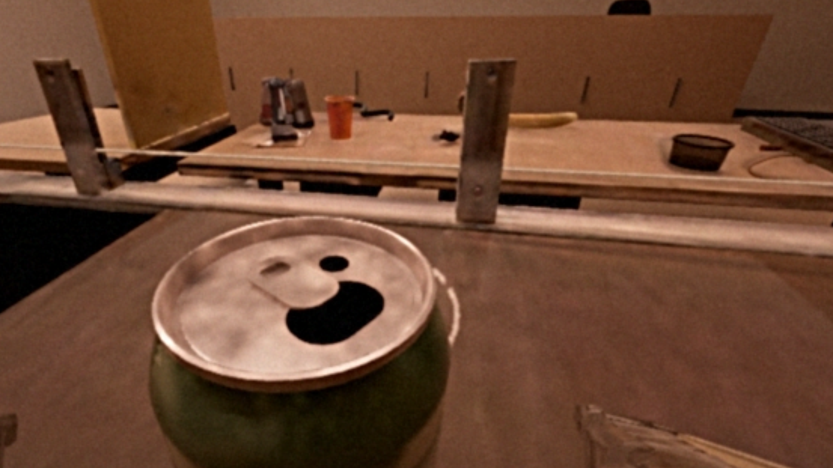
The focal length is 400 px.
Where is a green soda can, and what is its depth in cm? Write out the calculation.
Position in the image: (271, 312)
Opposite edges: (147, 378), (448, 378)
Span in pixels = 448 - 147 = 301 px
Physical span: about 5.6 cm
Distance from the camera = focal length * physical span / span in pixels = 400 * 5.6 / 301 = 7.4 cm
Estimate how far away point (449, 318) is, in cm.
26.3
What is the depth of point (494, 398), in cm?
20.7
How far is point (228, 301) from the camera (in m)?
0.083
